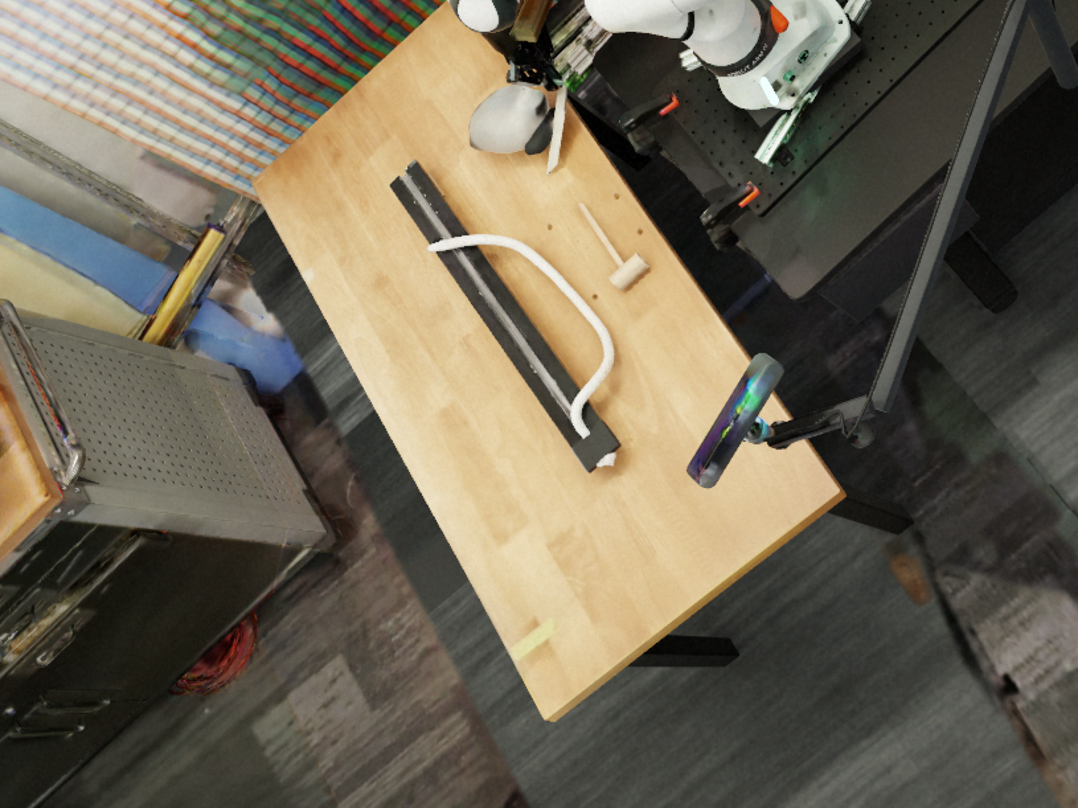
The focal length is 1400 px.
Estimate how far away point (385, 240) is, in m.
2.542
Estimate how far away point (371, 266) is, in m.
2.542
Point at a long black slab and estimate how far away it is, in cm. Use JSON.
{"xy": [521, 337], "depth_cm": 232.4}
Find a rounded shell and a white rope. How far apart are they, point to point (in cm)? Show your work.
Rounded shell: at (523, 115), depth ≈ 235.5 cm
White rope: at (609, 347), depth ≈ 227.9 cm
Gap across the image ≈ 41.6 cm
Depth gap = 235.5 − 227.9 = 7.6 cm
Total distance = √(gap across the image² + depth gap²) = √(41.6² + 7.6²) = 42.3 cm
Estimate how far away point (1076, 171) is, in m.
2.625
